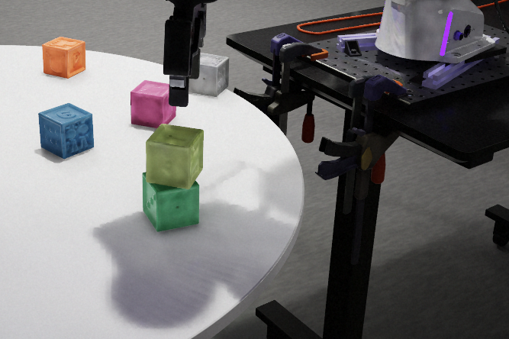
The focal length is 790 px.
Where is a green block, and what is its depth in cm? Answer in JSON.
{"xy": [157, 203], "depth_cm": 91.5}
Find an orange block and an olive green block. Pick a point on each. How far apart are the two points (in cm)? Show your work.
Orange block: pixel (62, 51), depth ~ 136.4 cm
Olive green block: pixel (175, 161), depth ~ 91.0 cm
Difference in the image plane ~ 27.5 cm
Depth difference = 136.4 - 91.0 = 45.4 cm
Total distance = sqrt(difference in the image plane**2 + depth difference**2) = sqrt(27.5**2 + 45.4**2) = 53.1 cm
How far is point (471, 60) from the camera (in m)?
1.38
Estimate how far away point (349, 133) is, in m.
1.28
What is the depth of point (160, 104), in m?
1.18
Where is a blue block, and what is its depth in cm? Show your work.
Pixel: (69, 137)
Edges: (39, 133), (92, 128)
Apparent size = sqrt((92 - 39)**2 + (133 - 128)**2) = 53 px
True size ~ 7.5 cm
Depth = focal length * true size / apparent size = 790 * 7.5 / 53 = 111.8 cm
